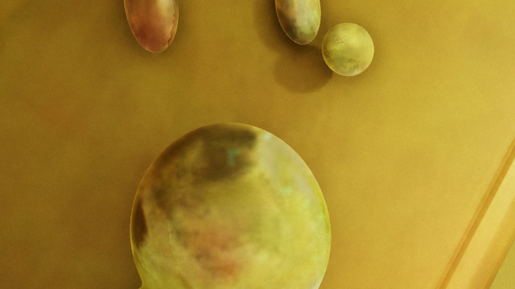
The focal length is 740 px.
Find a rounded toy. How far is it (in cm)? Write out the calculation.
Pixel: (210, 192)
Edge pixels: (131, 213), (323, 275)
Size in pixels = √((323 - 131)² + (275 - 213)²) = 202 px
True size ≈ 4.0 cm
Distance from the camera = focal length × true size / size in pixels = 740 × 4.0 / 202 = 14.7 cm
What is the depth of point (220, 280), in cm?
13.8
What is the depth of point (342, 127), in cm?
21.0
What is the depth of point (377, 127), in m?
0.211
